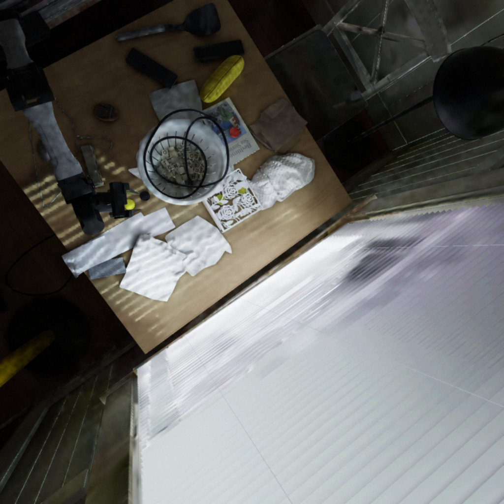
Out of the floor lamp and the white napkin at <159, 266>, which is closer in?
floor lamp
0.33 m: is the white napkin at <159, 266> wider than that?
Nope.
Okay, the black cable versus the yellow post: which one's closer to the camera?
black cable
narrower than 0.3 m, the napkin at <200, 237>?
Yep.
